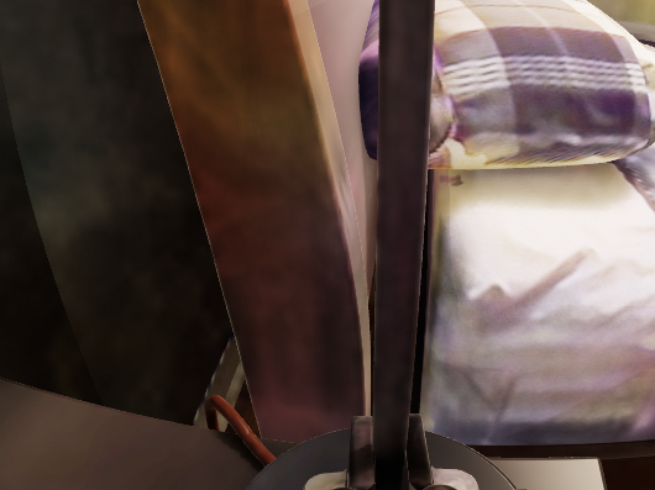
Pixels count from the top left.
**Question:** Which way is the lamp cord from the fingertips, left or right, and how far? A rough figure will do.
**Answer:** Left 9 centimetres.

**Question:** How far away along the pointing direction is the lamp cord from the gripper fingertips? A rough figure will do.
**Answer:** About 10 centimetres.

